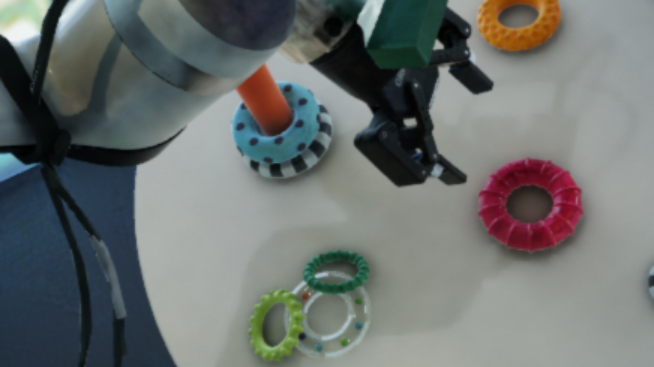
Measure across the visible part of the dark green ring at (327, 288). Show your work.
True size ≈ 6.2 cm
Edge pixels: (303, 272), (369, 272)
Size in the image = 369 - 303 = 66 px
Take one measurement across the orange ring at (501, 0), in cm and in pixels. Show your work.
True size ≈ 8.8 cm
Edge pixels: (477, 16), (561, 16)
Size in the image = 561 - 477 = 84 px
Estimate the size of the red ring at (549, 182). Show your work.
True size ≈ 9.3 cm
Edge pixels: (478, 205), (582, 205)
Size in the image = 582 - 478 = 104 px
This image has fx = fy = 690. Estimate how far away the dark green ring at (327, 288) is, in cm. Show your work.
Depth = focal length · true size / size in the image = 690 · 6.2 / 66 = 64.8 cm
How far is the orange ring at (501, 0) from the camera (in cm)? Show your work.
Depth = focal length · true size / size in the image = 690 · 8.8 / 84 = 72.3 cm
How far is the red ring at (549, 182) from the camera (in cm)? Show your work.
Depth = focal length · true size / size in the image = 690 · 9.3 / 104 = 61.7 cm
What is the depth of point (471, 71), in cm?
58.0
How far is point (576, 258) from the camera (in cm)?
62.4
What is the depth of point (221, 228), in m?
0.73
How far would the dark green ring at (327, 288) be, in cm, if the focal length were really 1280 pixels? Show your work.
Depth = focal length · true size / size in the image = 1280 · 6.2 / 66 = 120.2 cm
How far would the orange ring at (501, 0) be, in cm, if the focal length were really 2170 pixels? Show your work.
Depth = focal length · true size / size in the image = 2170 · 8.8 / 84 = 227.3 cm
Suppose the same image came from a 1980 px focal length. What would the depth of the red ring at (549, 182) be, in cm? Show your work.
Depth = focal length · true size / size in the image = 1980 · 9.3 / 104 = 177.1 cm
